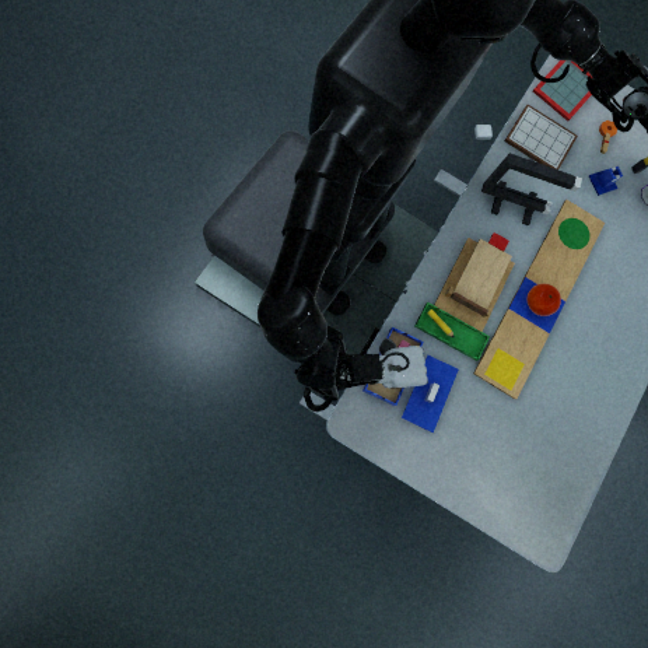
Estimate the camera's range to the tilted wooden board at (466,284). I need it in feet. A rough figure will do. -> ~4 feet
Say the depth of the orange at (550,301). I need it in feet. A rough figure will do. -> ~4 feet
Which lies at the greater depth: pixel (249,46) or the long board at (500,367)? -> pixel (249,46)
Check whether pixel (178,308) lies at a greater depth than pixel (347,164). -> yes
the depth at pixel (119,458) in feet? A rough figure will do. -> ~6 feet
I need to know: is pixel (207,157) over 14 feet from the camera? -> no
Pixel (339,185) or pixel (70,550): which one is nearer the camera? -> pixel (339,185)
